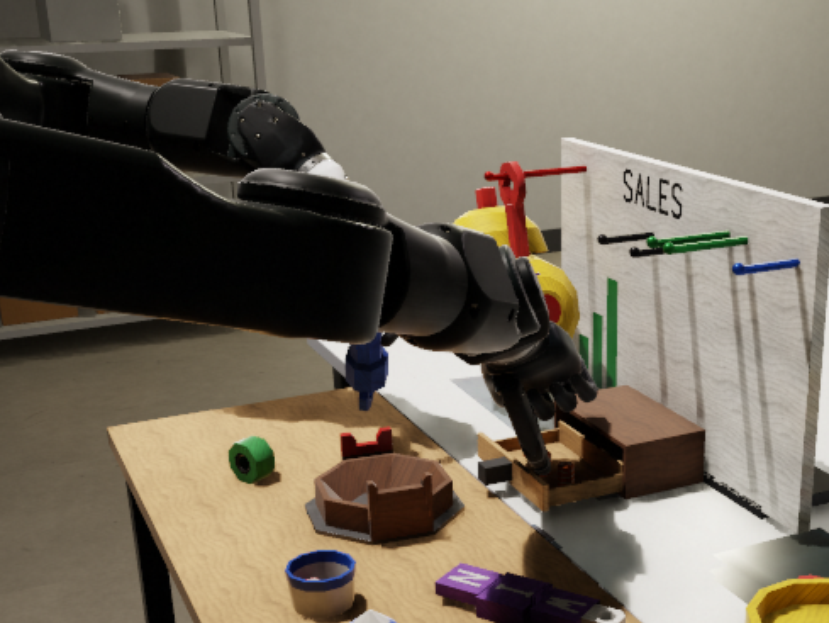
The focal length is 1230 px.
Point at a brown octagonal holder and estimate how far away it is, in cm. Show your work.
Pixel: (411, 488)
Endpoints: (315, 495), (448, 476)
Size in pixels = sqrt((448 - 315)^2 + (495 - 476)^2) = 134 px
Actual size: about 10.9 cm
Distance = focal length * actual size / size in pixels = 1230 * 10.9 / 134 = 100.1 cm
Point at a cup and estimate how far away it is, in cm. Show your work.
Pixel: (302, 591)
Endpoints: (288, 583), (353, 583)
Size in pixels = 353 - 288 = 65 px
Actual size: about 4.5 cm
Distance = focal length * actual size / size in pixels = 1230 * 4.5 / 65 = 85.2 cm
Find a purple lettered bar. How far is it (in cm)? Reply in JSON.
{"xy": [555, 608], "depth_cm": 83.0}
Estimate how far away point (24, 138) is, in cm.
54.4
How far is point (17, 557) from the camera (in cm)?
260.3
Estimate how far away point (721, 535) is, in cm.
96.8
